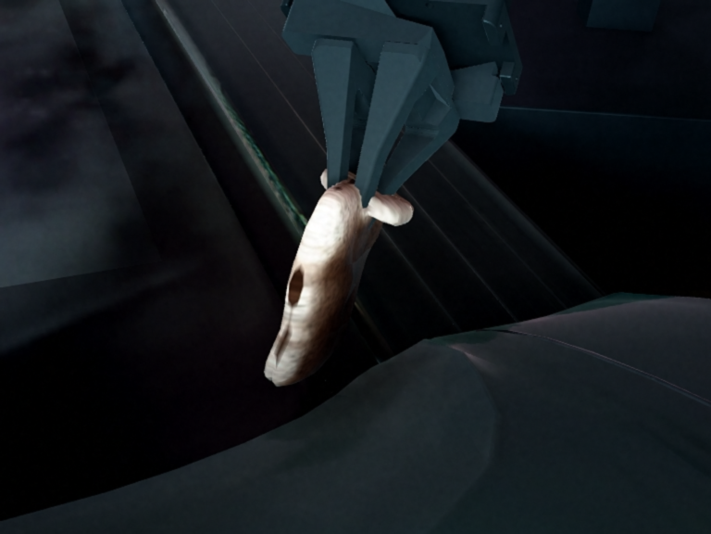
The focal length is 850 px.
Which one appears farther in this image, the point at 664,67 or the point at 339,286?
the point at 664,67

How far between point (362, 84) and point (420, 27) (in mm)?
38

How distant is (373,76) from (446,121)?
40mm

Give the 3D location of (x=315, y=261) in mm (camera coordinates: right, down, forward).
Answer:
(-16, -2, 347)

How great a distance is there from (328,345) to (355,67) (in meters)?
0.122

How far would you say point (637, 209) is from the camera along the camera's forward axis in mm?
888

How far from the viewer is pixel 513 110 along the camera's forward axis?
816 mm

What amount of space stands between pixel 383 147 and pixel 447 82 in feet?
0.156

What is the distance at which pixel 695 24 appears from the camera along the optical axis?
3.446ft

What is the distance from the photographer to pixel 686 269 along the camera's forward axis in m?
0.937

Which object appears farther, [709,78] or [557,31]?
[557,31]

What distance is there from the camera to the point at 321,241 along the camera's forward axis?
34.4 cm

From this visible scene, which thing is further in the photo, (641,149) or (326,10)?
(641,149)

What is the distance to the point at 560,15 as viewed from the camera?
1.035 m

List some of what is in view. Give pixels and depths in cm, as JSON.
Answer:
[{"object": "brown cream slab", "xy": [315, 324], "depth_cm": 35.9}]

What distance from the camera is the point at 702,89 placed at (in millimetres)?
887

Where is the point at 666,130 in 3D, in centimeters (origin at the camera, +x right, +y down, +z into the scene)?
(30.4, -13.3, 83.4)

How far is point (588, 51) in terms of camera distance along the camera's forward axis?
94.6cm
